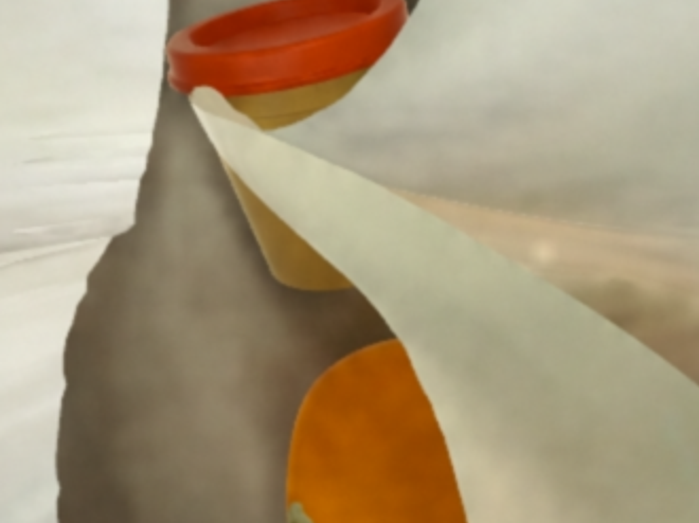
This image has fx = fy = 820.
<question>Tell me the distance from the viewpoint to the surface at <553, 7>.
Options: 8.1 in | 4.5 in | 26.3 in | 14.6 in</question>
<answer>4.5 in</answer>
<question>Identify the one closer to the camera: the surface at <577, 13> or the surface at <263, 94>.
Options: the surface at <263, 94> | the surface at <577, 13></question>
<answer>the surface at <577, 13></answer>
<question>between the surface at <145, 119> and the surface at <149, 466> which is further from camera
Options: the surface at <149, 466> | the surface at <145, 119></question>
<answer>the surface at <149, 466></answer>
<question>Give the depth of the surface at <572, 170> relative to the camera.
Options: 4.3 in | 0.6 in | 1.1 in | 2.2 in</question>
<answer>4.3 in</answer>
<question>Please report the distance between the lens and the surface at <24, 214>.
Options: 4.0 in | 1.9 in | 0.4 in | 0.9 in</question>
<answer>4.0 in</answer>
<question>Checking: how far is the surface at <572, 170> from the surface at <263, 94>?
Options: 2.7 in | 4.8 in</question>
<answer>2.7 in</answer>
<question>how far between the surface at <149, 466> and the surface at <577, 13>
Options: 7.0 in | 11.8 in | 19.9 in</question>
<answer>7.0 in</answer>
